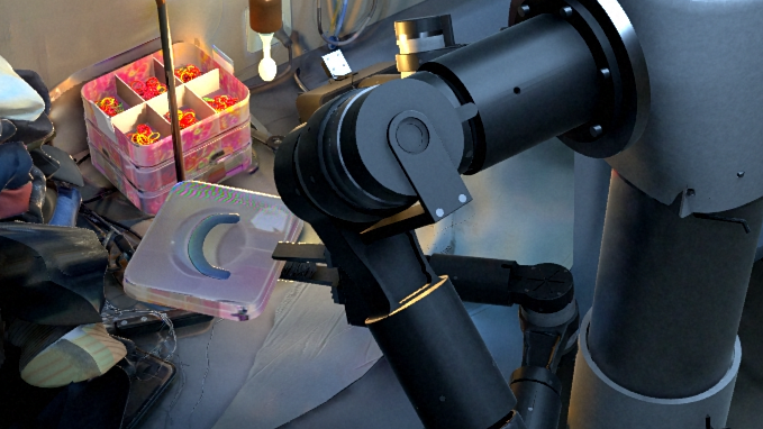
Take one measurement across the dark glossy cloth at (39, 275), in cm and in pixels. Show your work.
Physical span ≈ 10.6 cm
Endpoints: (36, 323), (44, 224)
Span in pixels = √((44 - 36)² + (323 - 224)²) = 99 px
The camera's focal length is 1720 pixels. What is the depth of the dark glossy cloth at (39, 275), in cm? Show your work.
Depth = focal length · physical span / span in pixels = 1720 · 10.6 / 99 = 184.2 cm
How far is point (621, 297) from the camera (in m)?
1.784
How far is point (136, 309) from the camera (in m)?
2.037
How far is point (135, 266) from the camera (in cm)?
182.2
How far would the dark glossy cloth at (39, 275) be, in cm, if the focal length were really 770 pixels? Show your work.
Depth = focal length · physical span / span in pixels = 770 · 10.6 / 99 = 82.4 cm
